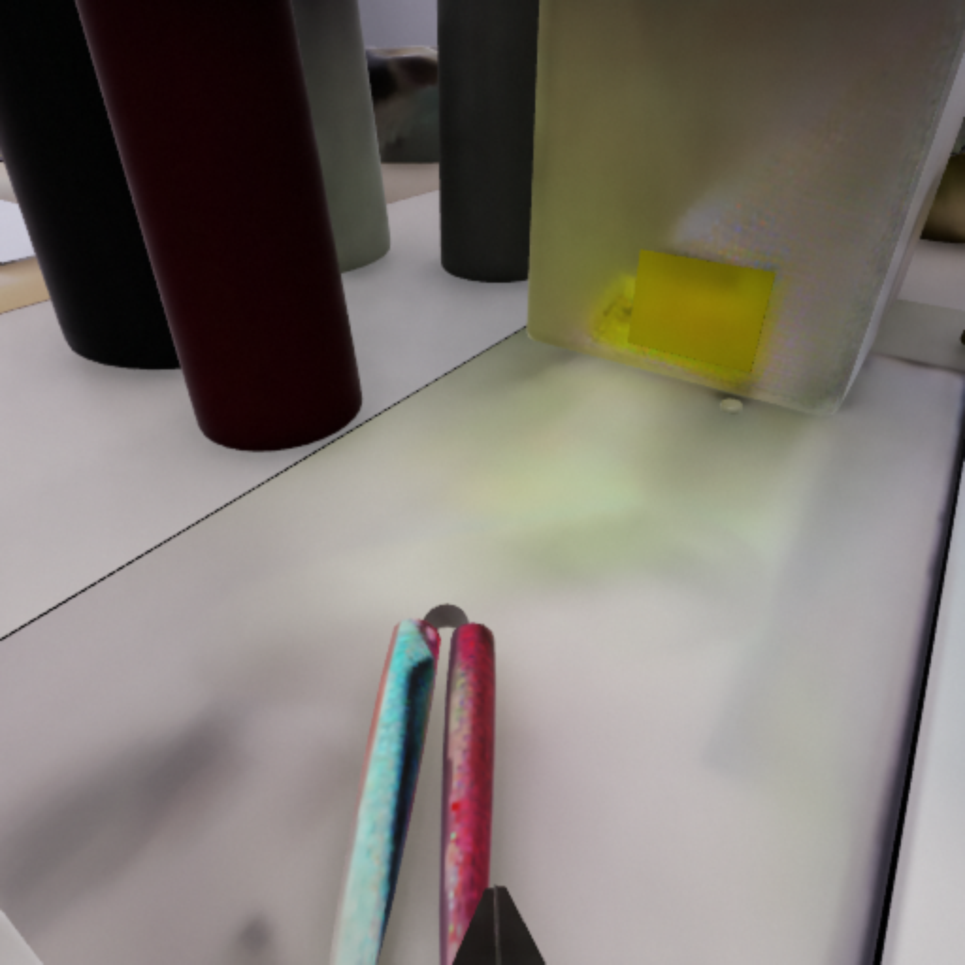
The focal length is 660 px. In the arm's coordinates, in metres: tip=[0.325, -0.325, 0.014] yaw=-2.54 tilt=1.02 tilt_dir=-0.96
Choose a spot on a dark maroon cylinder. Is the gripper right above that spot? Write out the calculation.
Dark maroon cylinder: at (244, 127)
Going straight down, the gripper lands at: (493, 950)
Gap right in the picture ~ -0.059 m
Gap up in the picture ~ 0.137 m
Picture right, in the arm's axes = (cos(yaw), sin(yaw)) = (cos(-2.54), sin(-2.54)) = (-0.824, -0.566)
Picture up, in the arm's axes = (-sin(yaw), cos(yaw)) = (0.566, -0.824)
Move = gap right * picture right + gap up * picture up = -0.059 * (-0.824, -0.566) + 0.137 * (0.566, -0.824) = (0.126, -0.079) m
Goal = tip + move = (0.325, -0.325) + (0.126, -0.079) = (0.451, -0.404) m
Length of the move = sqrt(0.126**2 + (-0.079)**2) = 0.149 m
Lined up (within 0.02 m)? 0.149 >= 0.02, so no
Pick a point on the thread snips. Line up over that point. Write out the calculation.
Thread snips: at (472, 811)
Going straight down, the gripper lands at: (493, 950)
Gap right in the picture ~ -0.003 m
Gap up in the picture ~ 0.015 m
Picture right, in the arm's axes = (cos(yaw), sin(yaw)) = (cos(-2.54), sin(-2.54)) = (-0.824, -0.566)
Picture up, in the arm's axes = (-sin(yaw), cos(yaw)) = (0.566, -0.824)
Move = gap right * picture right + gap up * picture up = -0.003 * (-0.824, -0.566) + 0.015 * (0.566, -0.824) = (0.011, -0.011) m
Goal = tip + move = (0.325, -0.325) + (0.011, -0.011) = (0.336, -0.336) m
Length of the move = sqrt(0.011**2 + (-0.011)**2) = 0.016 m
Lined up before moving (within 0.02 m)? 0.016 < 0.02, so yes
